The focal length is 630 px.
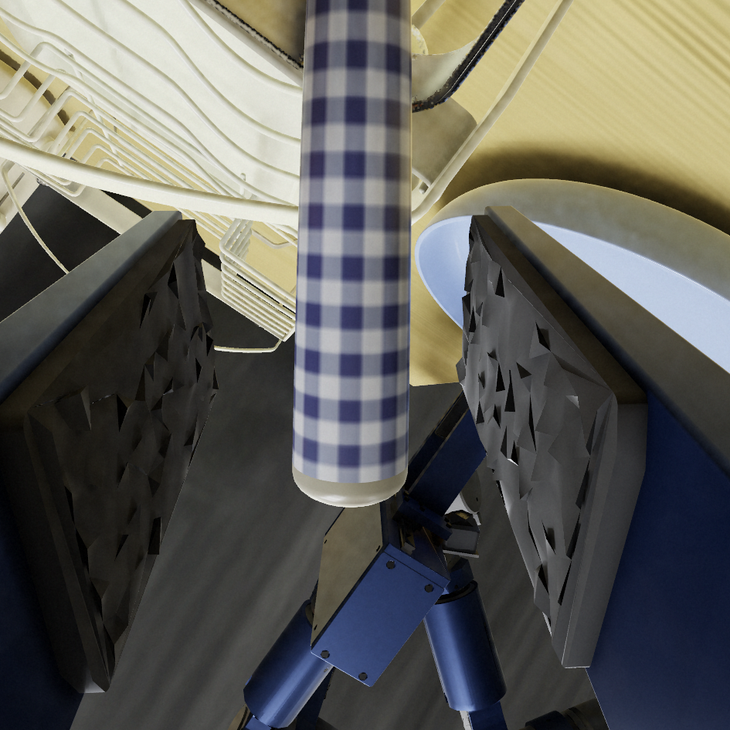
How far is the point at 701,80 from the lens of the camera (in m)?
0.18

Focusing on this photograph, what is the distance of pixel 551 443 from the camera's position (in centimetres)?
5.1

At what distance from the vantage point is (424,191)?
0.498ft

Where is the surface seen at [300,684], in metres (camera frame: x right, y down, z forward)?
(-0.045, 0.221, 0.432)

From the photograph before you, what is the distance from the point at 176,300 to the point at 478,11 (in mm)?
179

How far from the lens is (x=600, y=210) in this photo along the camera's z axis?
22.2 centimetres

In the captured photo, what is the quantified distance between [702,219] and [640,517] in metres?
0.23

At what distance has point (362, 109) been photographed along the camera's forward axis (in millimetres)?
69

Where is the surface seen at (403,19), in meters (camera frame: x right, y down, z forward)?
(0.004, -0.038, 0.069)

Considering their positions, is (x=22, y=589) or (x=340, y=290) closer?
(x=22, y=589)

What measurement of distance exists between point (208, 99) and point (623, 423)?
1.268 feet

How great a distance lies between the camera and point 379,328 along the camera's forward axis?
0.242 ft

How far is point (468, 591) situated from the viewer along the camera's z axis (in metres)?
0.65

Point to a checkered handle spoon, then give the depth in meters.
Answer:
(332, 266), 0.072 meters

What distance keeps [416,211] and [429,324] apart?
438 millimetres

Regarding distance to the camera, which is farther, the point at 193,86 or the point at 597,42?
the point at 193,86

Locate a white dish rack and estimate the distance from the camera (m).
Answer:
[98,203], 0.497 m

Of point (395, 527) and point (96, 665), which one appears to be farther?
point (395, 527)

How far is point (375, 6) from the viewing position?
0.220 feet
